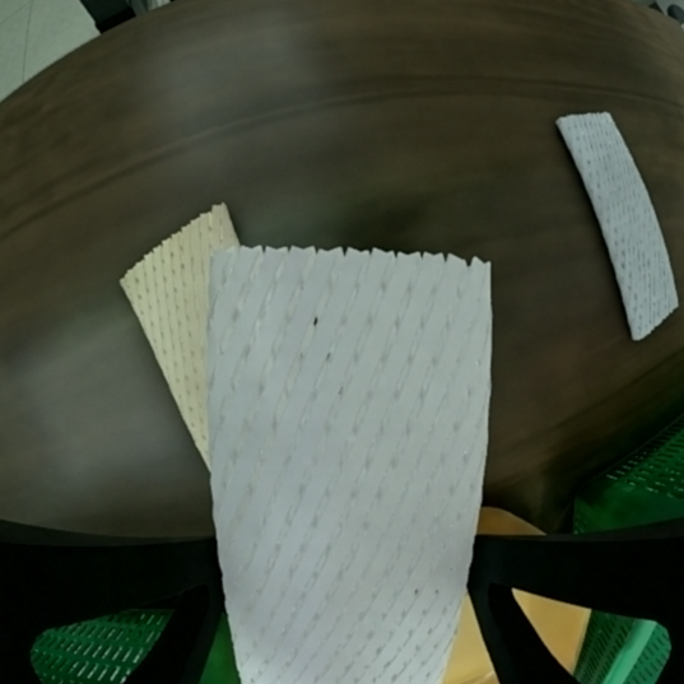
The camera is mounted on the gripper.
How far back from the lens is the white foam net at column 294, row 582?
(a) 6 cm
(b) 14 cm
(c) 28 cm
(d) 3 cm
a
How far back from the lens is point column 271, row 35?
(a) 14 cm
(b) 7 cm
a
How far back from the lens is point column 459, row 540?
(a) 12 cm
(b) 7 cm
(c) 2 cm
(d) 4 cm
b
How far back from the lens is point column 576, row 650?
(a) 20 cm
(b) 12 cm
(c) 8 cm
b
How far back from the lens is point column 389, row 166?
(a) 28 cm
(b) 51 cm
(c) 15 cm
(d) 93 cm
c
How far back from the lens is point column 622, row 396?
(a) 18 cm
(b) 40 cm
a
